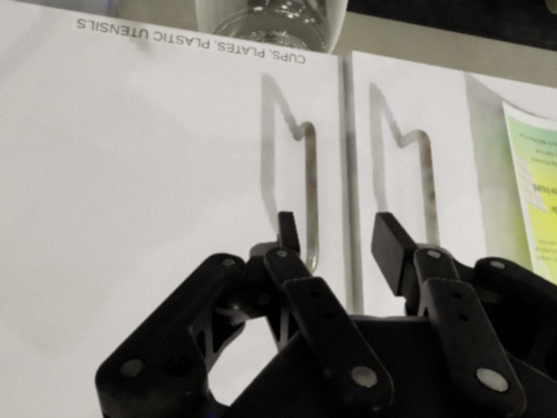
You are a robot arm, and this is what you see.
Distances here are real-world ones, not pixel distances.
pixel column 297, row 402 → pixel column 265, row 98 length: 23.6 cm.
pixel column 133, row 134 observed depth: 24.1 cm.
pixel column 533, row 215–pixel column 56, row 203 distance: 34.4 cm.
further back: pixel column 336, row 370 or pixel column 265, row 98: Pixel column 265, row 98.
